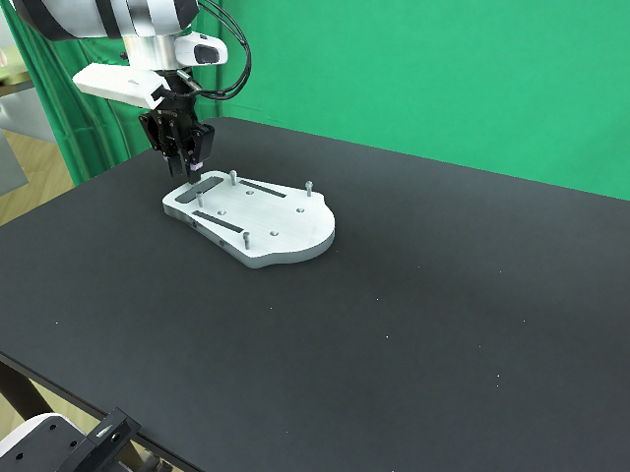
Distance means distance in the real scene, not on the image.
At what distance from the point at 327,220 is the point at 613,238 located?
0.44 m

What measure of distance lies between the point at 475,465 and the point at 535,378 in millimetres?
125

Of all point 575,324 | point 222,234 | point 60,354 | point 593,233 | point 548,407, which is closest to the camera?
point 548,407

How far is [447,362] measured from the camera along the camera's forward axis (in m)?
0.42

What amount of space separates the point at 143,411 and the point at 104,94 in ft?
1.24

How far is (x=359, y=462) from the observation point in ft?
1.12

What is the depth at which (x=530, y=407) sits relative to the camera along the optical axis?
1.264 feet

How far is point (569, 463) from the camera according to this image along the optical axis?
1.131ft

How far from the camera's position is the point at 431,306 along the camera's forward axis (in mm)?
488

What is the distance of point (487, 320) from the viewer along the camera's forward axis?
1.550 feet

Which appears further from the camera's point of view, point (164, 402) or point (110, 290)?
point (110, 290)

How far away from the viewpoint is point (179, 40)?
0.51 meters

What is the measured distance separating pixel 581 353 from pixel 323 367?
287 millimetres

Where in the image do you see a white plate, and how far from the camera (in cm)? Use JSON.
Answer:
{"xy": [231, 213], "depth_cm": 60.4}

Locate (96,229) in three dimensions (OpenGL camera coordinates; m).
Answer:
(-0.333, 0.010, -0.602)

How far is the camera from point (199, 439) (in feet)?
1.17

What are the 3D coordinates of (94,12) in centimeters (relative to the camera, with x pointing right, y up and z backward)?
(-22.0, 22.2, -39.2)

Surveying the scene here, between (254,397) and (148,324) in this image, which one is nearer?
(254,397)
